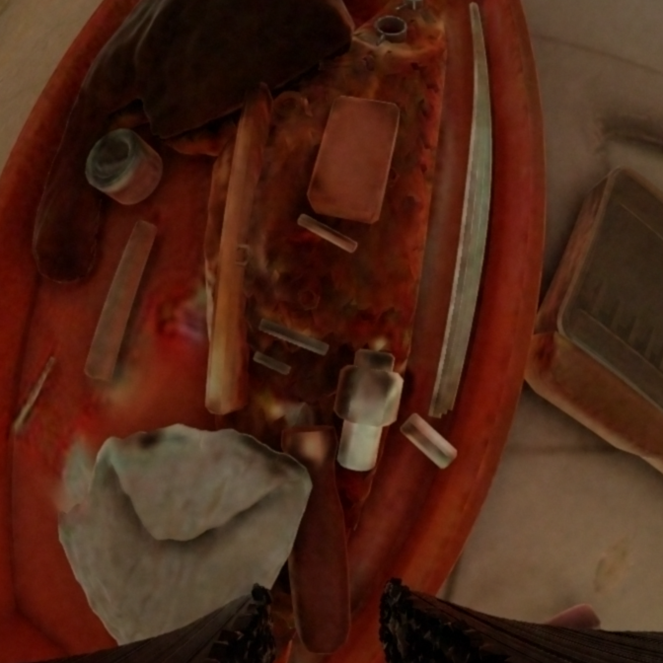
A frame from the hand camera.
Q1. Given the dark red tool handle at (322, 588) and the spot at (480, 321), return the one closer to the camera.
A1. the dark red tool handle at (322, 588)

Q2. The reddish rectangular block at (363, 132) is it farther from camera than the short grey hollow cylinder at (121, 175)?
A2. no

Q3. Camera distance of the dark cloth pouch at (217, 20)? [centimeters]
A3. 10.2 cm

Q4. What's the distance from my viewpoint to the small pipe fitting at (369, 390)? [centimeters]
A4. 10.8 cm

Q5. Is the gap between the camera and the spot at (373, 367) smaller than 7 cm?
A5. no

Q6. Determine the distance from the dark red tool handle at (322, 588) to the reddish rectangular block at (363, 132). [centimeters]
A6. 14.3 cm

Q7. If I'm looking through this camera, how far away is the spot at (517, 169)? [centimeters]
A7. 11.9 cm

